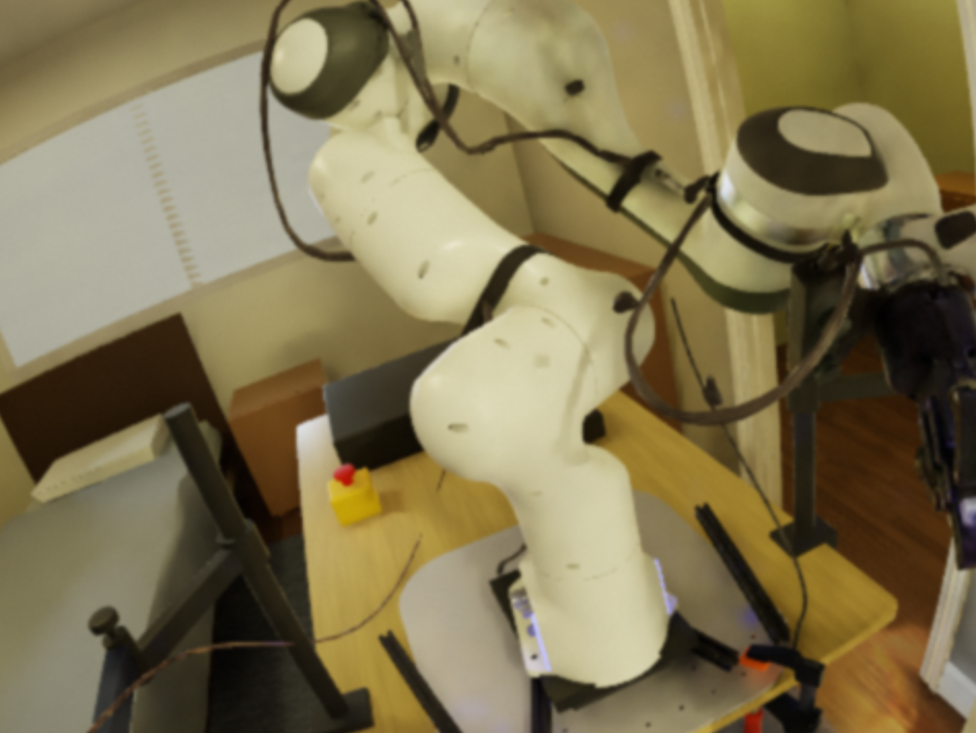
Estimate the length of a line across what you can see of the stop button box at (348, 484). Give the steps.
Physical size ≈ 10.1 cm
Edges: (341, 465), (362, 518)
Apparent size = √((362 − 341)² + (518 − 465)²) = 57 px
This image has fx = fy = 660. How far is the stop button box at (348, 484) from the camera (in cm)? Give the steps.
Distance from the camera = focal length × physical size ÷ apparent size = 660 × 10.1 ÷ 57 = 116.9 cm
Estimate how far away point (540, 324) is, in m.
0.500
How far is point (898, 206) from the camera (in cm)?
37.5
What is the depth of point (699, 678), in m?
0.660
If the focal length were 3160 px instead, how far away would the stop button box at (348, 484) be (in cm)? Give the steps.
Distance from the camera = focal length × physical size ÷ apparent size = 3160 × 10.1 ÷ 57 = 559.9 cm
